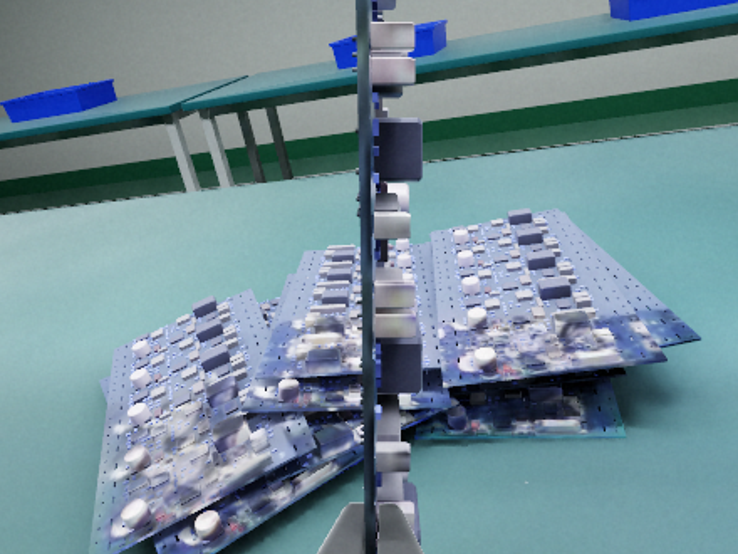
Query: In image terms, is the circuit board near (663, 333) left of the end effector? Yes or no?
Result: No
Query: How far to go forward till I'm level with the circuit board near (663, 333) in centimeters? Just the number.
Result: 18.1
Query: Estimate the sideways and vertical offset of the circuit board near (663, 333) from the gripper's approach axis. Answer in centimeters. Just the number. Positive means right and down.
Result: (14.0, 5.3)
